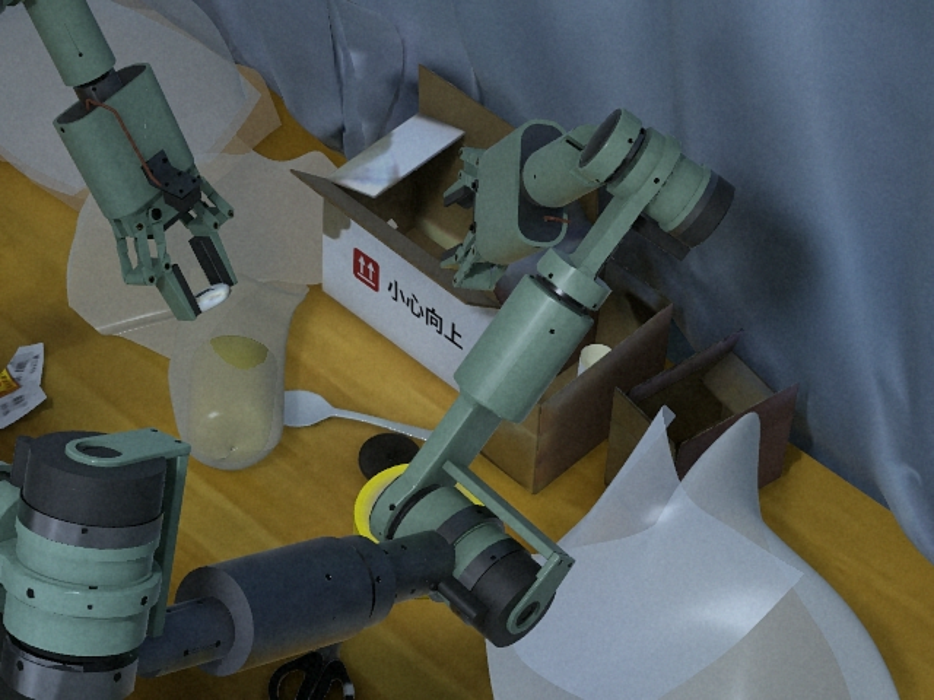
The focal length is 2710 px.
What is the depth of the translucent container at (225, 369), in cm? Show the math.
Real size ≈ 10.4 cm
Edges: (171, 359), (284, 380)
Size in the image = √((284 − 171)² + (380 − 359)²) = 115 px
Depth = focal length × real size / size in the image = 2710 × 10.4 / 115 = 245.1 cm
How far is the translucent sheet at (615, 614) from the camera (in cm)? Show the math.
Real size ≈ 18.5 cm
Edges: (551, 682), (710, 515)
Size in the image = √((710 − 551)² + (682 − 515)²) = 231 px
Depth = focal length × real size / size in the image = 2710 × 18.5 / 231 = 217.0 cm
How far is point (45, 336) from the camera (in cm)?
248.8
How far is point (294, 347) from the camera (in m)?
2.49
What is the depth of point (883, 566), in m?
2.35
